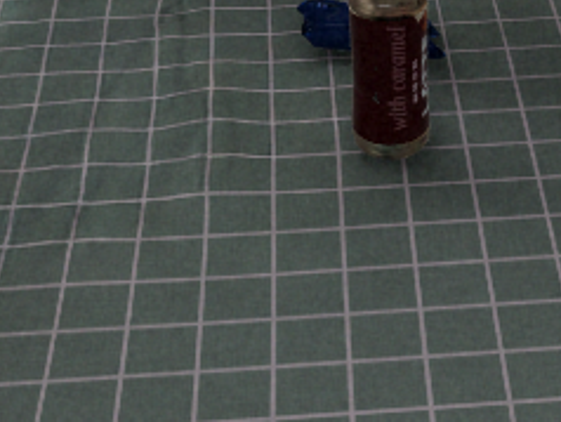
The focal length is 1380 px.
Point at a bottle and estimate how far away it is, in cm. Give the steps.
Pixel: (394, 109)
Opposite edges: (351, 66), (426, 64)
Size in pixels = √((426 - 351)² + (66 - 64)²) = 75 px
Real size ≈ 5.3 cm
Depth = focal length × real size / size in pixels = 1380 × 5.3 / 75 = 97.5 cm
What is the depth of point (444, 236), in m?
0.946
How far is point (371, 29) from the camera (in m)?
0.944
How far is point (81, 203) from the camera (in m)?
0.988
